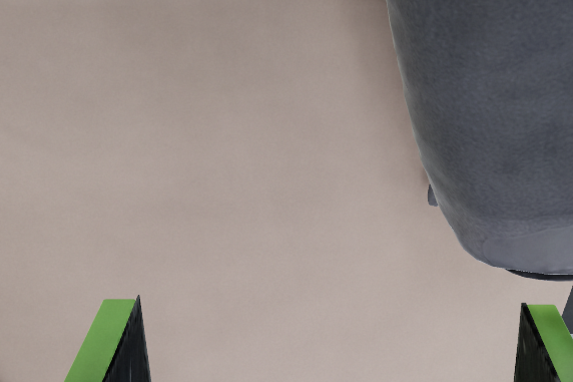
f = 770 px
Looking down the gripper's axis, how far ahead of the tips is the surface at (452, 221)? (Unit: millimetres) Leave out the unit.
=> 106
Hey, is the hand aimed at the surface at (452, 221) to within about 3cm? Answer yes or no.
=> No
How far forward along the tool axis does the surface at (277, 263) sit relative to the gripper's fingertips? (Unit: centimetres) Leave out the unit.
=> 16.0
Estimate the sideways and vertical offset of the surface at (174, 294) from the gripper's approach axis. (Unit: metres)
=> 0.073 to the left; 0.083 down
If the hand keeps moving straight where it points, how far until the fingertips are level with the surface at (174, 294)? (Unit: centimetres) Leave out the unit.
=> 15.5
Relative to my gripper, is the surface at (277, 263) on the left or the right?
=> left
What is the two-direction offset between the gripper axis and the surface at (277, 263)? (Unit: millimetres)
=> 24 to the left; 69 down
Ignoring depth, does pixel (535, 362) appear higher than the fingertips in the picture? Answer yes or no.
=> No
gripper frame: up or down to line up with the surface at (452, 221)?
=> down
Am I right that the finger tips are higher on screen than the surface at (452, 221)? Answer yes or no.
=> No
